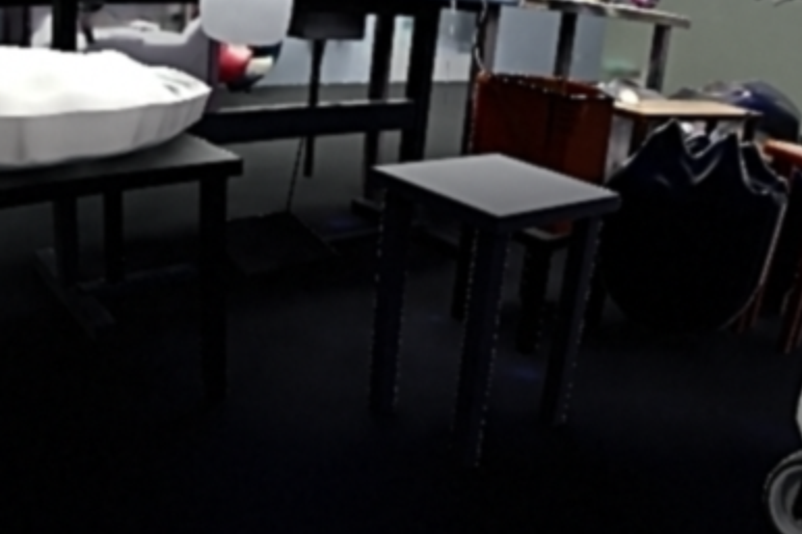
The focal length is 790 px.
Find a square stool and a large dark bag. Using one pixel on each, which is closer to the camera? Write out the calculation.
Square stool: pixel (537, 194), depth ≈ 119.6 cm
Large dark bag: pixel (659, 260), depth ≈ 162.6 cm
Comparison: 119.6 < 162.6
Answer: square stool
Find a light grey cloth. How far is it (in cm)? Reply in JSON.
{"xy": [260, 7], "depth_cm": 132.2}
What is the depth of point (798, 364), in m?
1.790
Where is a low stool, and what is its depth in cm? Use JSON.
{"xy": [537, 271], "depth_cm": 159.5}
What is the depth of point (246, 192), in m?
2.508
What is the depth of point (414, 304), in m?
1.841
